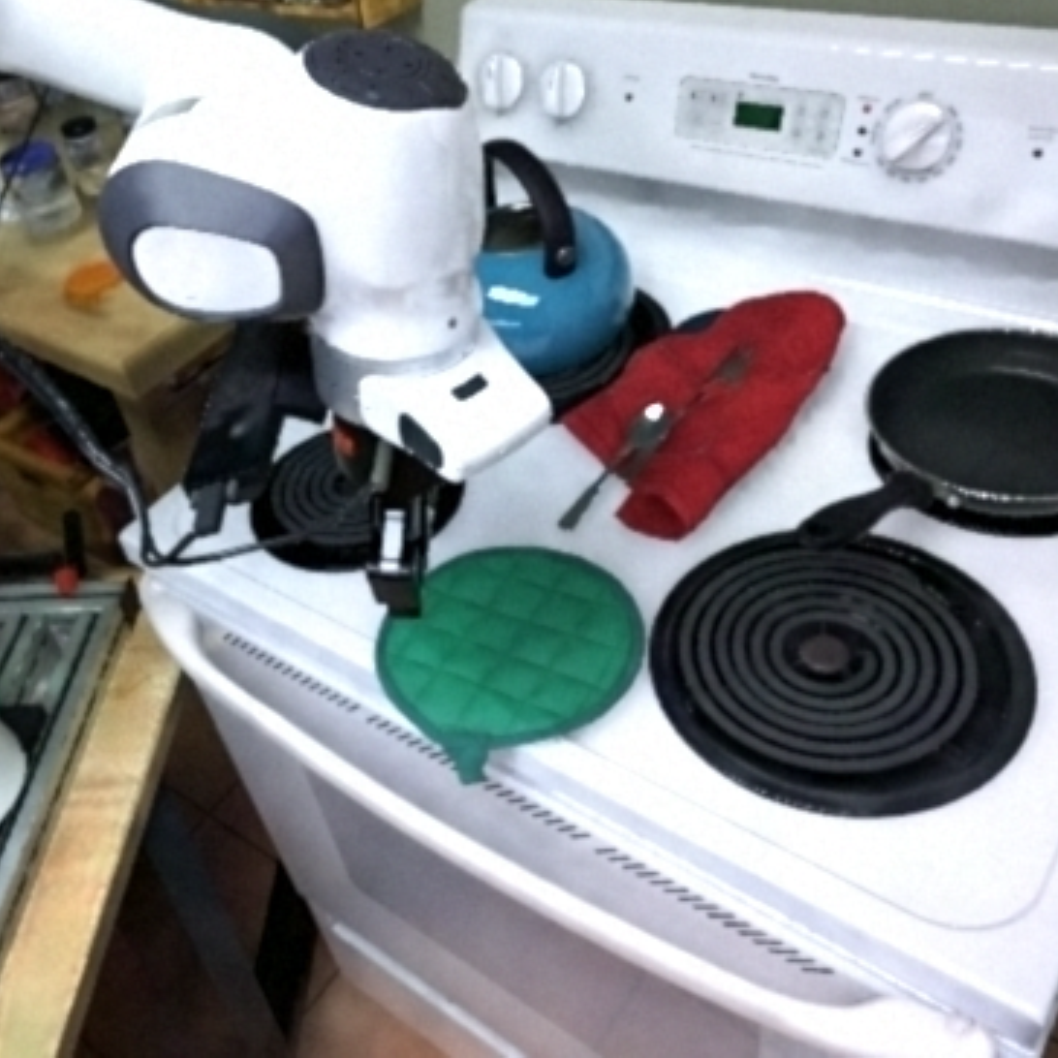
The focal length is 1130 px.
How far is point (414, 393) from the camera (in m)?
0.547
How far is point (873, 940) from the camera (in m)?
0.632
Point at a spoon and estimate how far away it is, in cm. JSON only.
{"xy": [571, 518], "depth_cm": 91.4}
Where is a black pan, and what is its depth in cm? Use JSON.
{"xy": [1039, 437], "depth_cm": 87.5}
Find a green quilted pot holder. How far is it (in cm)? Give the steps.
Position in the image: (559, 655)
Edge pixels: (395, 706), (624, 586)
Apparent span = sqrt((624 - 395)^2 + (706 - 586)^2) = 259 px
Actual span ≈ 19.4 cm
Depth = focal length * actual span / apparent span = 1130 * 19.4 / 259 = 84.6 cm
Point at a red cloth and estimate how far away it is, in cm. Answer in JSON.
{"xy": [684, 501], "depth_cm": 88.3}
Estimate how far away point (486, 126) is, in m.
1.174
